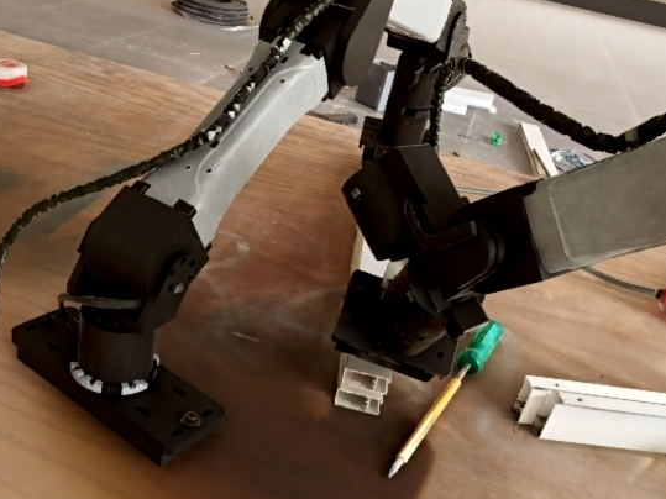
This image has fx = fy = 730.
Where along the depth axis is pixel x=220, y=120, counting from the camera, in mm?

592

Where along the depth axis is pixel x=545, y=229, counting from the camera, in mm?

429

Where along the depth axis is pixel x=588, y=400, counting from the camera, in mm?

696

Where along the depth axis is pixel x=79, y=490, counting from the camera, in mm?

511

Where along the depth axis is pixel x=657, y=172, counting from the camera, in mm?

390

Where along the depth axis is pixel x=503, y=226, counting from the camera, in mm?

446

